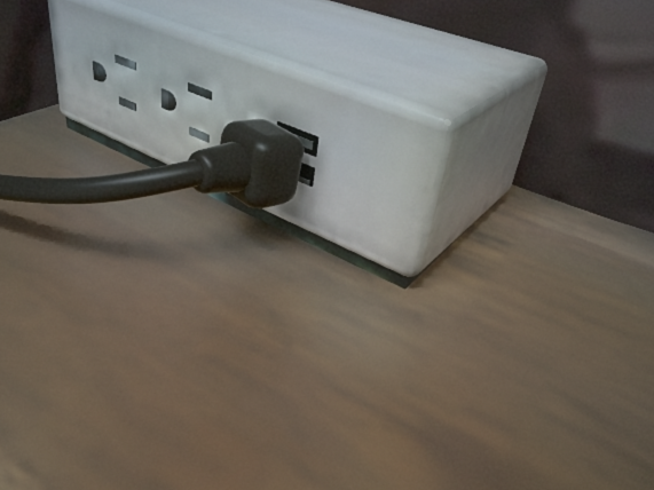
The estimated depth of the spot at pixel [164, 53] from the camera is 18 cm.
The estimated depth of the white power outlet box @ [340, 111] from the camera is 15 cm.
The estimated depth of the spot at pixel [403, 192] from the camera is 15 cm.
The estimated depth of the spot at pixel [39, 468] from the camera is 11 cm.
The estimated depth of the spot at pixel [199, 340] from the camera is 14 cm.
